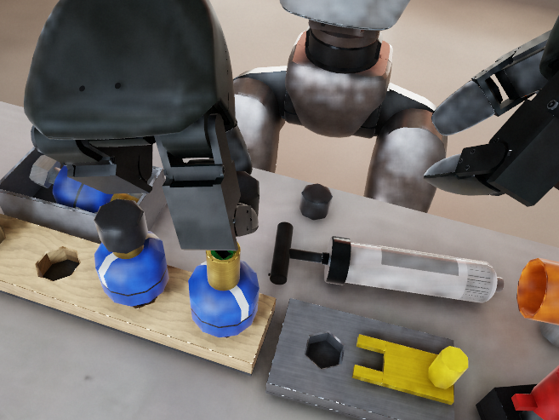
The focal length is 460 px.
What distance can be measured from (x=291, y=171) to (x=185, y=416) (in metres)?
1.313

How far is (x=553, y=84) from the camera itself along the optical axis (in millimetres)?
193

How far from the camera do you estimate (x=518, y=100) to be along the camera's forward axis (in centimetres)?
27.0

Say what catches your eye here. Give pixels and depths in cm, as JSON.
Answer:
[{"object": "valve key", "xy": [548, 405], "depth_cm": 26.6}, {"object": "grey rectangular block", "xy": [321, 344], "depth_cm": 34.7}]

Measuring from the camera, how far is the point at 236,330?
0.310 meters

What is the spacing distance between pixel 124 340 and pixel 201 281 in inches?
3.70

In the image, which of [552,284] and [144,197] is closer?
[552,284]

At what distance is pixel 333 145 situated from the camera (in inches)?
67.18

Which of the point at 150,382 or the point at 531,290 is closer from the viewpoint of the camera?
the point at 150,382

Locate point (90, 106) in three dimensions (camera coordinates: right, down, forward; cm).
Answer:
(-7.3, -4.0, 17.9)

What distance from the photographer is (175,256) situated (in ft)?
1.308

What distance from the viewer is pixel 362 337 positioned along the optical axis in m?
0.332

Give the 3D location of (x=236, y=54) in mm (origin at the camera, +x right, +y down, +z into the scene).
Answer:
(-195, -700, 2097)

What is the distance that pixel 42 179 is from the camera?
0.388m

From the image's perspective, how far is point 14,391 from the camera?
31.1cm

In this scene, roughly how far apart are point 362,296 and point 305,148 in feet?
4.357

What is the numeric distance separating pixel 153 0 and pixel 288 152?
4.856ft
